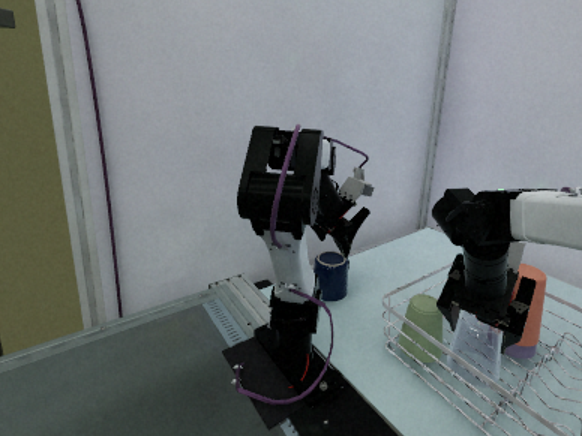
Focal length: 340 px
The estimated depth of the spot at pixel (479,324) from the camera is 53.9 cm.
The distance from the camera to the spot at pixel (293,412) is 56.4 cm.
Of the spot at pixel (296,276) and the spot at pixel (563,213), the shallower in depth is the spot at pixel (563,213).
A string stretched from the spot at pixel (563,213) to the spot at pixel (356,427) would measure 42.6 cm.
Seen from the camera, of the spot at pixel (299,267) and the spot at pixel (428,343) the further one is the spot at pixel (428,343).
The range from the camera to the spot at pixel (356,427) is 54.2 cm.
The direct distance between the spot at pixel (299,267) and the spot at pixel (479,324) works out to 31.0 cm.
